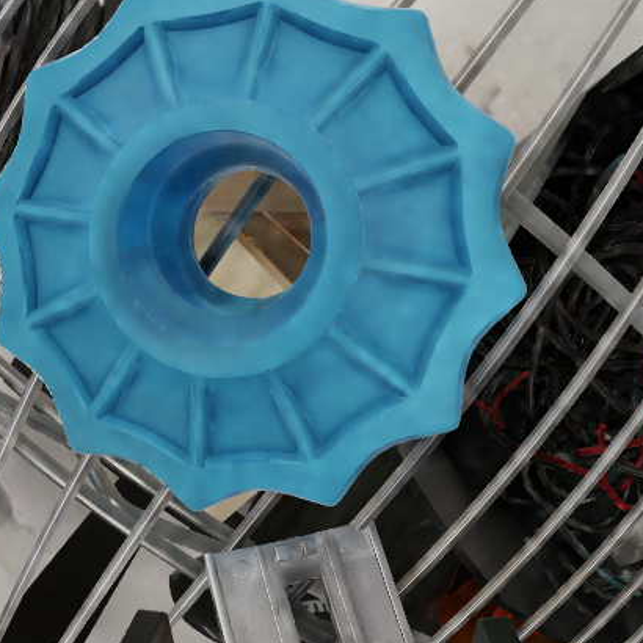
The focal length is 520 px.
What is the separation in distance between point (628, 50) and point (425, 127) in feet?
3.097

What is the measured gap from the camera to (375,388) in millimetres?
71

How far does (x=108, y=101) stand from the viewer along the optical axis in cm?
6.5

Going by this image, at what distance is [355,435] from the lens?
7.0cm

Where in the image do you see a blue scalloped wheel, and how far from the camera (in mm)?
(348, 115), 63 mm

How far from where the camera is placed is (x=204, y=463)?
0.072m

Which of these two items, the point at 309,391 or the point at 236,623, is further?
the point at 236,623

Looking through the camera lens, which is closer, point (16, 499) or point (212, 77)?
point (212, 77)

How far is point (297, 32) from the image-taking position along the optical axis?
0.207ft

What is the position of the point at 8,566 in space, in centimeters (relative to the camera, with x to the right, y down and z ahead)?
(-69.0, 53.7, 91.8)

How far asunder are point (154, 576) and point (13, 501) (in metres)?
0.325

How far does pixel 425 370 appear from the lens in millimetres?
68

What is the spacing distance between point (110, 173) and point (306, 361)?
1.40 inches

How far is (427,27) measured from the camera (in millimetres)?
62

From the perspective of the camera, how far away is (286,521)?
450mm

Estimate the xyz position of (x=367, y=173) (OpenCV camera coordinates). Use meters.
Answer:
(0.006, -0.018, 0.063)

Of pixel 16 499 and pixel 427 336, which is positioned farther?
pixel 16 499
